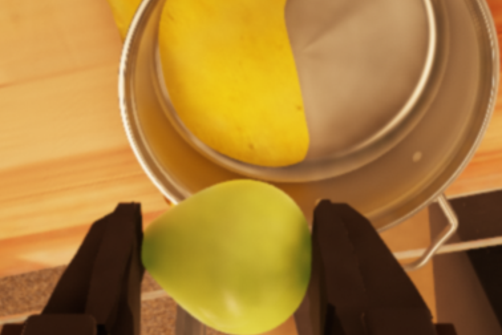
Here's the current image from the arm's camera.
How wide do my fingers need to spread to hold the green fruit @ (219, 278), in mm? Leave out the unit.
34

Distance of the silver metal pot @ (387, 121) relative to the green fruit @ (219, 278), in mm? Leave out the unit.
98

Please report the distance between the lens and the silver metal pot @ (387, 121). Answer in mm. Leave out the unit.
211

